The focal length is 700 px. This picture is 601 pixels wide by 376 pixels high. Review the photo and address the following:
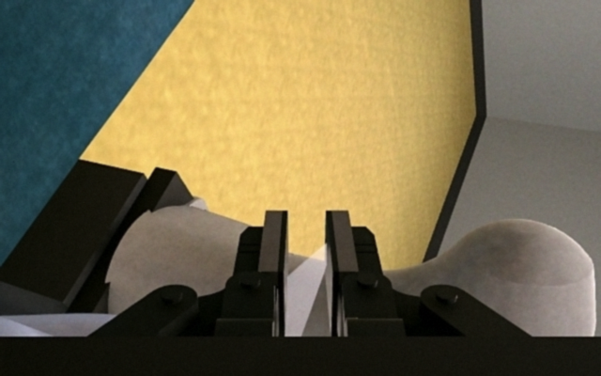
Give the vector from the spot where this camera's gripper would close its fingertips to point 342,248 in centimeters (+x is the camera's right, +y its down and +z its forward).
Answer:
(0.9, -0.2, -2.1)

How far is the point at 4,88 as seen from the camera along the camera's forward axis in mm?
495

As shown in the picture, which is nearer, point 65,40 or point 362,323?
point 362,323

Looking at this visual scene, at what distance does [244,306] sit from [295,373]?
12.0 cm

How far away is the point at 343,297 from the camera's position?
0.17m

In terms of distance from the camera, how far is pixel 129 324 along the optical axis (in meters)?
0.15

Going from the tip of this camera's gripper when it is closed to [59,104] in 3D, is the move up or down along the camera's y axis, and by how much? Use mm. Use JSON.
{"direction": "up", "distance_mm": 83}

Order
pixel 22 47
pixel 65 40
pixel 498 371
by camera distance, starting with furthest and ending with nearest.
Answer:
pixel 65 40 → pixel 22 47 → pixel 498 371

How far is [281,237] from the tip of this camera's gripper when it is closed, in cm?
1.8

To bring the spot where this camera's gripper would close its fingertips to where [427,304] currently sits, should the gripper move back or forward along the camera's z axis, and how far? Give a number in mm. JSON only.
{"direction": "back", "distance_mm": 46}

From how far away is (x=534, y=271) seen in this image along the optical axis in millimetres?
455

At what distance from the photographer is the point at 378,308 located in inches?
6.31

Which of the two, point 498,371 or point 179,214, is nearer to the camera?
point 498,371

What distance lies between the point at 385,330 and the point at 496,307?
1.116 feet

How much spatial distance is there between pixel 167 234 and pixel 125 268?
47 mm

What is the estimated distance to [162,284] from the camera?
1.952 ft

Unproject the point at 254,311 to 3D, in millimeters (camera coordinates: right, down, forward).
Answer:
(-10, 28, 159)

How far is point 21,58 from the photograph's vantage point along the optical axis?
50.3cm

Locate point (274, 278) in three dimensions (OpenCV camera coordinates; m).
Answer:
(-0.007, 0.023, 0.177)

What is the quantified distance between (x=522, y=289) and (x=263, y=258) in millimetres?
316

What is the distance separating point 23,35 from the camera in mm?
501

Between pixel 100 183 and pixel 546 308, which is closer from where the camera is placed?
pixel 546 308

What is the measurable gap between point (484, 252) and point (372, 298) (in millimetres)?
330

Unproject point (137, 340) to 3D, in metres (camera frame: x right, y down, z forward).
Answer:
(-0.011, 0.010, 0.046)

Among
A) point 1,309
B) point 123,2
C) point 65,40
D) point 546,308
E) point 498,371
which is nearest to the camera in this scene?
point 498,371

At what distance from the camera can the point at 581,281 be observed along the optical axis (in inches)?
18.10

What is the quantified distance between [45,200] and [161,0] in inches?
8.34
